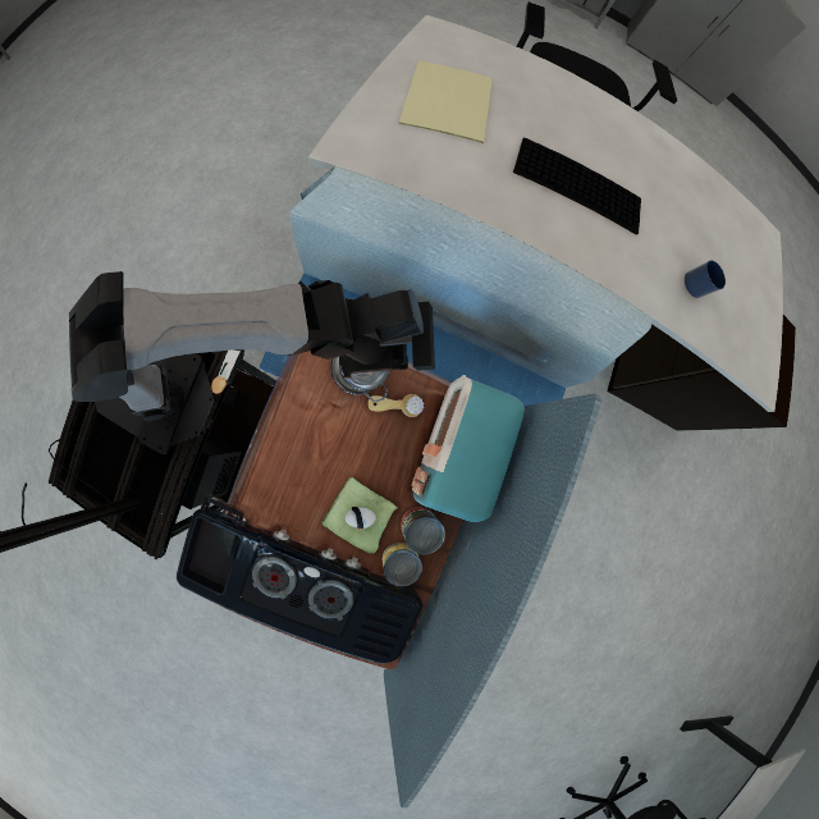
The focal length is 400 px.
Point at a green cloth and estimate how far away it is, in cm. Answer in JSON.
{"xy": [358, 538], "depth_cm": 70.9}
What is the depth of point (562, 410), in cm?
53.7
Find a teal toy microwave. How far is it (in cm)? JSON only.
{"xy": [477, 439], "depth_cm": 59.9}
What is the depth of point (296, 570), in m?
0.66
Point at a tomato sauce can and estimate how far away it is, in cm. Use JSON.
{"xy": [422, 522], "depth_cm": 65.8}
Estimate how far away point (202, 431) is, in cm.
70.7
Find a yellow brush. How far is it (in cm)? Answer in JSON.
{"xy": [410, 403], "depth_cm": 71.6}
